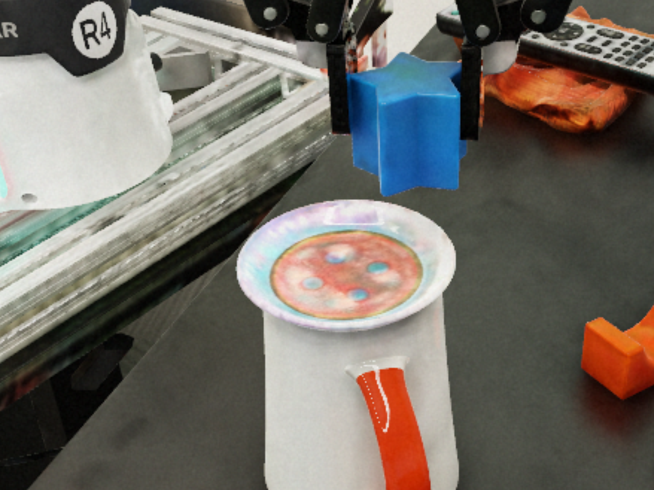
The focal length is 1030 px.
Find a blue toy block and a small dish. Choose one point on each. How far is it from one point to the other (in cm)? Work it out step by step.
Blue toy block: at (388, 110), depth ≈ 36.5 cm
Small dish: at (295, 280), depth ≈ 42.3 cm
Difference across the image ≈ 6.9 cm
Depth difference = 42.3 − 36.5 = 5.8 cm
Straight-line distance = √(difference across the image² + depth difference²) = √(6.9² + 5.8²) = 9.0 cm
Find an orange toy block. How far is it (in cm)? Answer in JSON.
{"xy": [639, 355], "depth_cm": 49.4}
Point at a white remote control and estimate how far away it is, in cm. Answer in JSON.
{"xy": [621, 54], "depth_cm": 73.6}
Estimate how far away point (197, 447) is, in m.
0.51
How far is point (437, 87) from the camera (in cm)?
36.9
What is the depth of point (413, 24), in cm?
187.8
